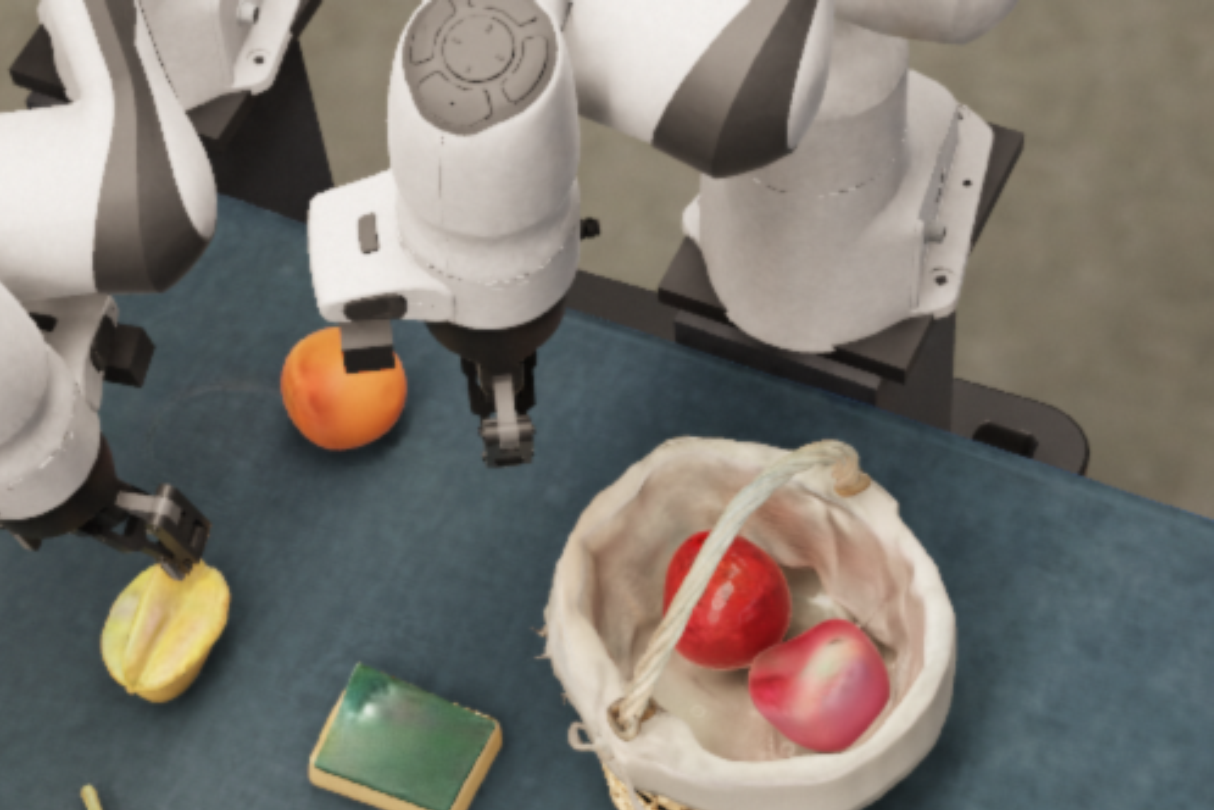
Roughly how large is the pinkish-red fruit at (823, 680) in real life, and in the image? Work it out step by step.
Actual size ~ 7.4 cm
Edges: (775, 729), (867, 636)
Size in pixels = sqrt((867 - 775)**2 + (729 - 636)**2) = 131 px
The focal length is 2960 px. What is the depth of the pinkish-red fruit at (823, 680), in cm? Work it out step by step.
Distance = focal length * actual size / size in pixels = 2960 * 7.4 / 131 = 167.2 cm
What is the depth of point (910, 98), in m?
1.850
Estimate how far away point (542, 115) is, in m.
1.295
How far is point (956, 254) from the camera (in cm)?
188.6
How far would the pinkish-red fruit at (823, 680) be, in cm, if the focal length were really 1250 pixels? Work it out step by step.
Distance = focal length * actual size / size in pixels = 1250 * 7.4 / 131 = 70.6 cm
